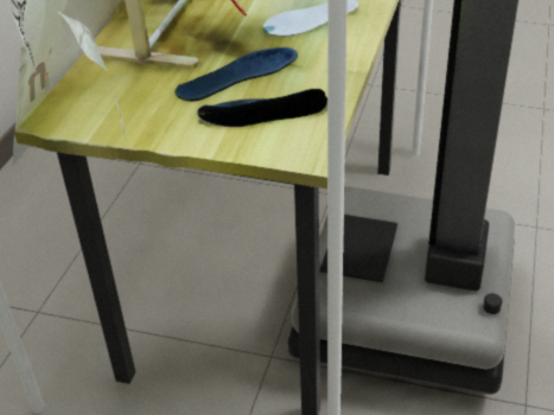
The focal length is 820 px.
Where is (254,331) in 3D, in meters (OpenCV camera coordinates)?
(-0.051, 0.300, 2.042)

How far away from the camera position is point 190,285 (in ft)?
7.108

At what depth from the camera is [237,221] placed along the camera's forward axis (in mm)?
2338

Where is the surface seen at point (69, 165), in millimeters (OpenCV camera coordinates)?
(-371, -78, 1522)

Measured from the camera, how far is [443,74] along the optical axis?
2864 millimetres

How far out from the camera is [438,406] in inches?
72.99

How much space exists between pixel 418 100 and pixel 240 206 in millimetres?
609

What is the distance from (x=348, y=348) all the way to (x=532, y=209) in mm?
809

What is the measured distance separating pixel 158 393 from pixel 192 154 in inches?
29.91

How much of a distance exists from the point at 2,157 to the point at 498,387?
5.279 ft

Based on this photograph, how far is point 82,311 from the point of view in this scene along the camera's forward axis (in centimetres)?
212.0

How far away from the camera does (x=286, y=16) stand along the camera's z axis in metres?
1.688

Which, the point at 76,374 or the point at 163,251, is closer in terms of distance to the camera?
the point at 76,374

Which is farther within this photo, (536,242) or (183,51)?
(536,242)

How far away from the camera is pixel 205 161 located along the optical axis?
1.369 m

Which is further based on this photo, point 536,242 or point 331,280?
point 536,242

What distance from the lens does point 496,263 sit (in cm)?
189.1
